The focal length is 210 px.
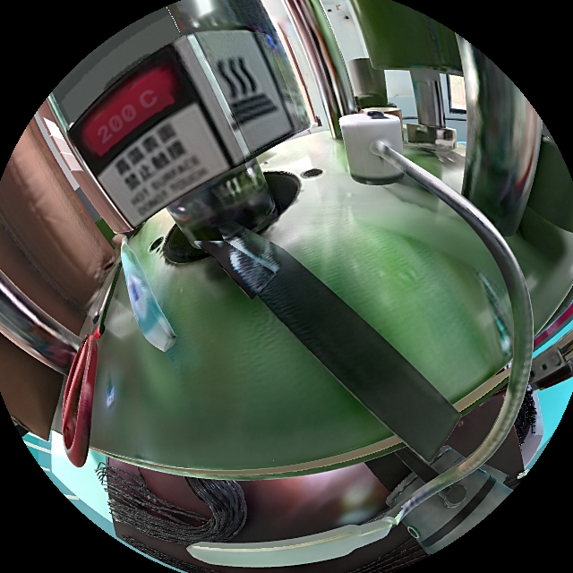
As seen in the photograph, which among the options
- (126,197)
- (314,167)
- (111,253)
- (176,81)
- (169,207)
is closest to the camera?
(176,81)

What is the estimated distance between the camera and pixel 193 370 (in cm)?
6.2

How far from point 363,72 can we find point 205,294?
252 millimetres

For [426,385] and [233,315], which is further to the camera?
[233,315]

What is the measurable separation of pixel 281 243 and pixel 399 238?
0.05 m

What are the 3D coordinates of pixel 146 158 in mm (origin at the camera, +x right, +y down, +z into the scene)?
(-45, -41, 48)

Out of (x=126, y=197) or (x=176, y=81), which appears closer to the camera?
(x=176, y=81)

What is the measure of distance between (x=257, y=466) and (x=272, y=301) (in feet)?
0.16

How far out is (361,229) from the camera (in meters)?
0.08

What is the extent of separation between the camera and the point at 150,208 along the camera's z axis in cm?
6.1

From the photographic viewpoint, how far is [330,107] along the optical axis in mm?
148

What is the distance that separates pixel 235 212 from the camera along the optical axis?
4.29 inches

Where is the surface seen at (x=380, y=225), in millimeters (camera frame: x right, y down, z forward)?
(39, -25, 78)

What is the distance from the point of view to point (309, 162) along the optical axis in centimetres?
14.6

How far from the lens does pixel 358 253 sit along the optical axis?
0.237ft

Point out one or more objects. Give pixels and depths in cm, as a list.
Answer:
- red scissors [81,374]: 6.3 cm

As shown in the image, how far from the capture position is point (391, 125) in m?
0.07

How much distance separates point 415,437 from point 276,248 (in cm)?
7.7
